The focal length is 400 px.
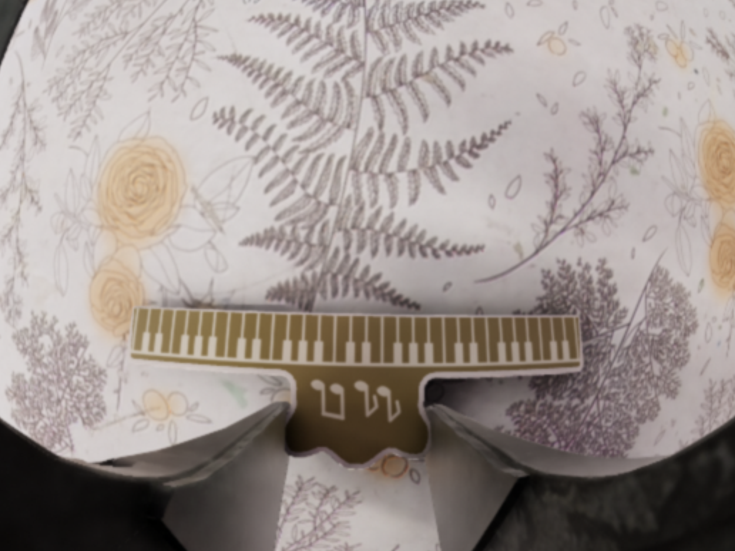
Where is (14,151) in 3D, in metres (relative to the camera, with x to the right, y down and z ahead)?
(-0.155, -0.056, 0.124)

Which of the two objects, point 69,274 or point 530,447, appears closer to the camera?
point 530,447

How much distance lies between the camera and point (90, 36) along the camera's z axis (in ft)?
0.392

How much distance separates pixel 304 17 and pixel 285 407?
0.422ft

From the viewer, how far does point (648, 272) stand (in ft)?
0.419

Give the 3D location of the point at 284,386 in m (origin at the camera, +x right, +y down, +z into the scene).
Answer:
(-0.028, 0.038, 0.132)

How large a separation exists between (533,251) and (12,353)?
0.731 feet

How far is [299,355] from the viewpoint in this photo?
0.115 meters

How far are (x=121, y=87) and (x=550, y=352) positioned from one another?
179mm

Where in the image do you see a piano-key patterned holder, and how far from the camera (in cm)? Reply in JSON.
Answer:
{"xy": [352, 358], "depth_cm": 11.5}

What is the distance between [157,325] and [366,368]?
6.7 centimetres

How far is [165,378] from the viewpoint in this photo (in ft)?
0.433

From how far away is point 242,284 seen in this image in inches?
5.06

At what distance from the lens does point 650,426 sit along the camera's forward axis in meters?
0.133

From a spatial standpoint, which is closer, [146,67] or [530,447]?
[530,447]

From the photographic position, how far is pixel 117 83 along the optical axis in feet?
0.400

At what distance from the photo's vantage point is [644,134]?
0.404ft
